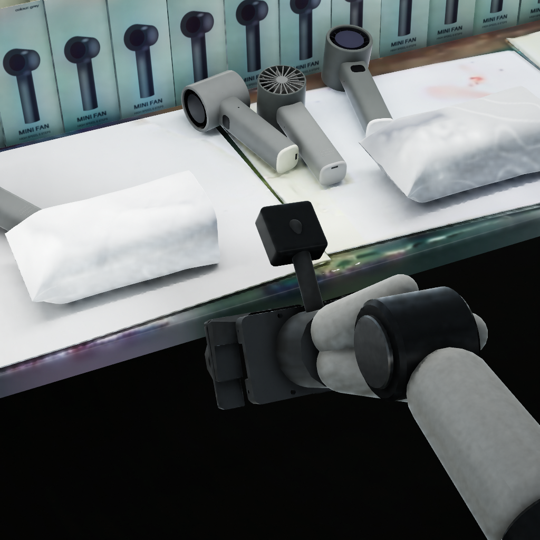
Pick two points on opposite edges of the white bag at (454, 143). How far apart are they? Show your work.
True size ≈ 9.3 cm
Edge pixels: (445, 107), (467, 189)
Size in pixels = √((467 - 445)² + (189 - 107)²) = 85 px
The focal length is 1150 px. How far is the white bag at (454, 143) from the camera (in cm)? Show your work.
Distance = focal length · true size / size in pixels = 1150 · 9.3 / 85 = 125.8 cm
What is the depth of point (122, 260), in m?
1.10
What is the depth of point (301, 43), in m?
1.42
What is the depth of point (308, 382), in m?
0.82
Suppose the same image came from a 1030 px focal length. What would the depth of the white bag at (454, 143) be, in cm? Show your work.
Distance = focal length · true size / size in pixels = 1030 · 9.3 / 85 = 112.7 cm
